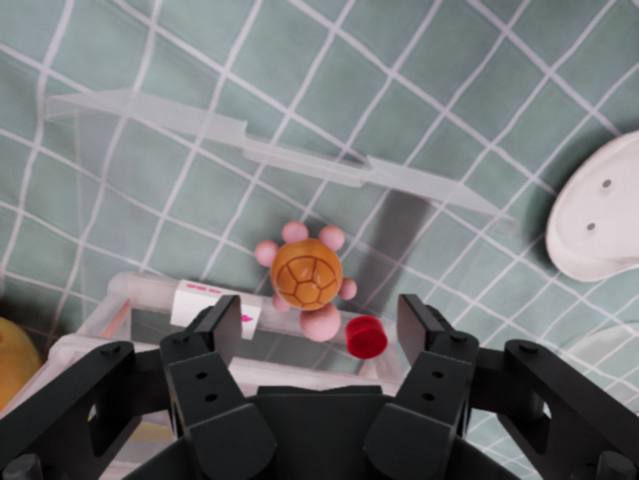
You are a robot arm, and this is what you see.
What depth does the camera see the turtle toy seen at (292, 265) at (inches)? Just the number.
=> 7.7
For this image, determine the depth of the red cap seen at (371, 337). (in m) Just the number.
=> 0.258
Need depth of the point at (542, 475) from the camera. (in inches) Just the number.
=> 3.2
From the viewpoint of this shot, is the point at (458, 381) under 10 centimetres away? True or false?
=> True.
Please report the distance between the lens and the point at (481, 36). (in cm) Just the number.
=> 17.7
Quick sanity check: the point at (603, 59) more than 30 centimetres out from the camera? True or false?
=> False.
